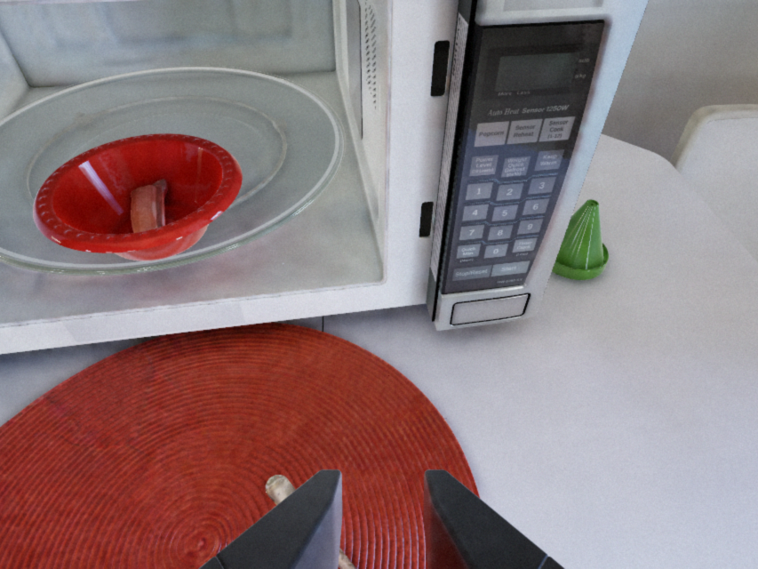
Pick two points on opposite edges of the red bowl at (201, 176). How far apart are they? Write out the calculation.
Actual span ≈ 14.3 cm
Opposite edges: (35, 197), (235, 197)
Span in the image = 235 - 35 = 200 px
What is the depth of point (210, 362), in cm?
41.2
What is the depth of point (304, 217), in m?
0.46
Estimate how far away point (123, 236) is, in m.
0.33
